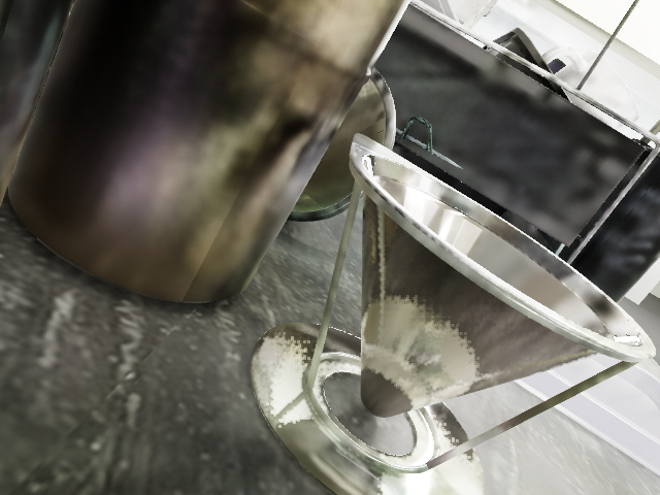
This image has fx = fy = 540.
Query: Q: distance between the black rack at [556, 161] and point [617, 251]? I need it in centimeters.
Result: roughly 9.0 cm
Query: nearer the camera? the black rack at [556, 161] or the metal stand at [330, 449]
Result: the metal stand
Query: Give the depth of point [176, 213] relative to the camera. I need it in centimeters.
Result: roughly 17.7 cm
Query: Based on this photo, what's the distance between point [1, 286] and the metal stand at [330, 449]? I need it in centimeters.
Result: roughly 11.1 cm
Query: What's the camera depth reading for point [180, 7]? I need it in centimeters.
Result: roughly 15.3 cm
